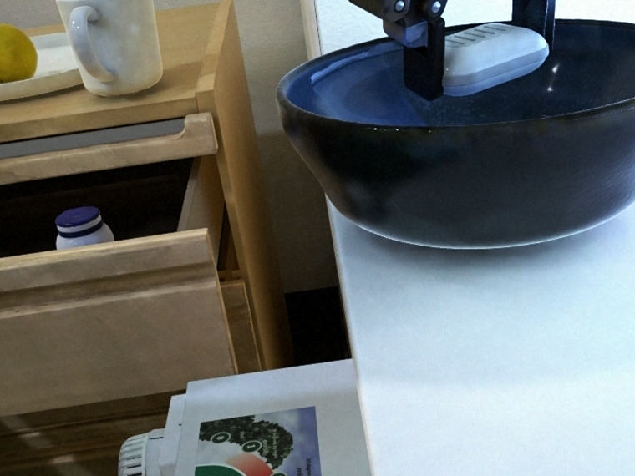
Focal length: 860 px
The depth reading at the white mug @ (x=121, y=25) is 83 centimetres.
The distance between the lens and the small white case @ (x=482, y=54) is 37 centimetres.
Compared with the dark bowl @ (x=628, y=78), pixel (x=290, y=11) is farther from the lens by 112 centimetres.
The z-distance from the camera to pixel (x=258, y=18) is 153 centimetres.
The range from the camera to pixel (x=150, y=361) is 72 centimetres.
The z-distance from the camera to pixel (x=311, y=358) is 177 centimetres.
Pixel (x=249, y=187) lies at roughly 110 centimetres from the camera.
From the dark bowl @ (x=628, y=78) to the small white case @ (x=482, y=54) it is 8 centimetres.
